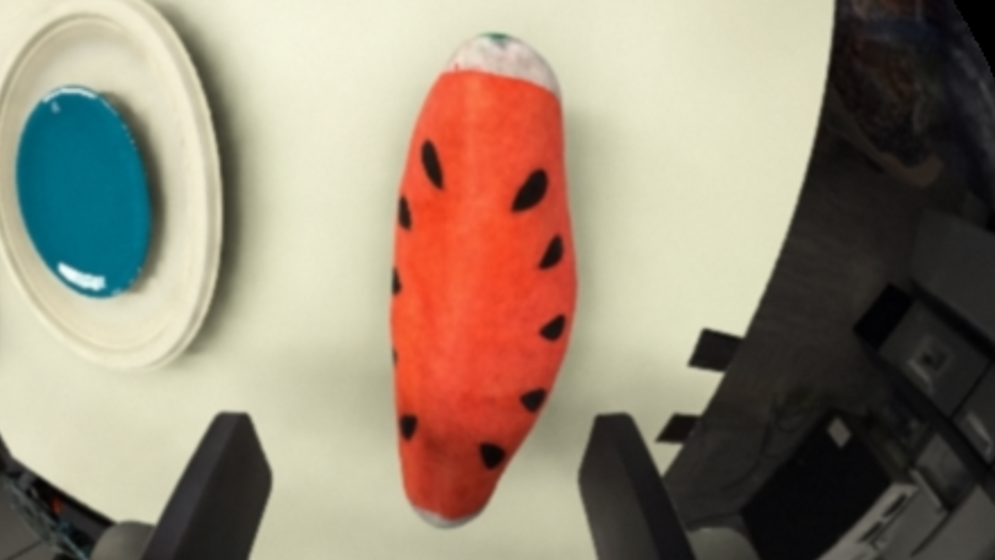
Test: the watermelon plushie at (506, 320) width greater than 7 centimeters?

no

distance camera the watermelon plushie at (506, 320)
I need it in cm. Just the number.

10.3

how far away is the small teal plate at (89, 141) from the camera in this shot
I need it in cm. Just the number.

11.7

